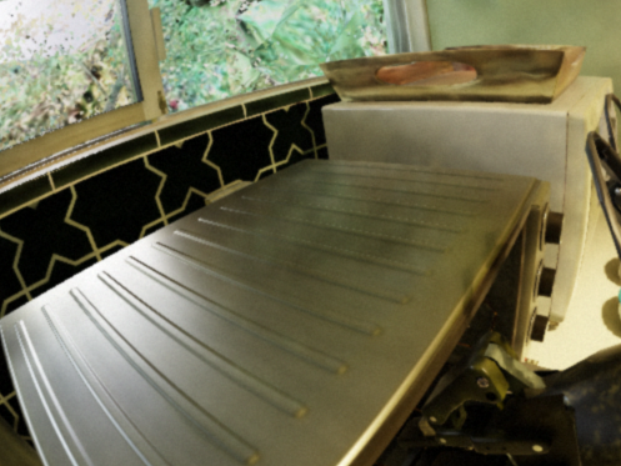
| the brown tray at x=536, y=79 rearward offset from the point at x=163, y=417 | 214 mm. |
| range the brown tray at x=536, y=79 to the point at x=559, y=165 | 104 mm. |
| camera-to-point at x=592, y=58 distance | 714 mm. |
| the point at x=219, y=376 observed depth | 177 mm. |
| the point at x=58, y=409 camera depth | 163 mm. |
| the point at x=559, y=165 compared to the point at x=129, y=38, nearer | The point at x=559, y=165. |
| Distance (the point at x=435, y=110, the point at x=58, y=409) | 482 mm. |
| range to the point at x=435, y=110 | 457 mm. |
